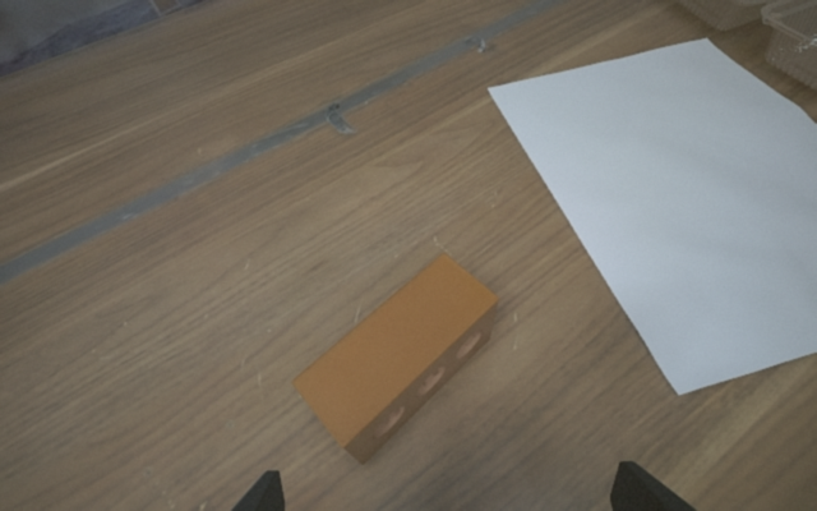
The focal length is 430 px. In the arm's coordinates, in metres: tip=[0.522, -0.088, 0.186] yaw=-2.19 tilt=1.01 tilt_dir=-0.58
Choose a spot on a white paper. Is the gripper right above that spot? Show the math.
White paper: pixel (659, 208)
Going straight down, the gripper lands at: (445, 508)
Error right in the picture ~ 0.157 m
Error up in the picture ~ 0.177 m
Picture right, in the arm's axes = (cos(yaw), sin(yaw)) = (cos(-2.19), sin(-2.19)) = (-0.580, -0.814)
Picture up, in the arm's axes = (-sin(yaw), cos(yaw)) = (0.814, -0.580)
Move = error right * picture right + error up * picture up = 0.157 * (-0.580, -0.814) + 0.177 * (0.814, -0.580) = (0.053, -0.230) m
Target = tip + move = (0.522, -0.088) + (0.053, -0.230) = (0.575, -0.318) m
Distance to move = sqrt(0.053**2 + (-0.230)**2) = 0.236 m
Lined up (within 0.02 m)? 0.236 >= 0.02, so no
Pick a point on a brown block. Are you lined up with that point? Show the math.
Brown block: pixel (433, 344)
Going straight down, the gripper lands at: (445, 508)
Error right in the picture ~ -0.002 m
Error up in the picture ~ 0.062 m
Picture right, in the arm's axes = (cos(yaw), sin(yaw)) = (cos(-2.19), sin(-2.19)) = (-0.580, -0.814)
Picture up, in the arm's axes = (-sin(yaw), cos(yaw)) = (0.814, -0.580)
Move = error right * picture right + error up * picture up = -0.002 * (-0.580, -0.814) + 0.062 * (0.814, -0.580) = (0.052, -0.034) m
Target = tip + move = (0.522, -0.088) + (0.052, -0.034) = (0.574, -0.122) m
Distance to move = sqrt(0.052**2 + (-0.034)**2) = 0.062 m
Lined up (within 0.02 m)? 0.062 >= 0.02, so no
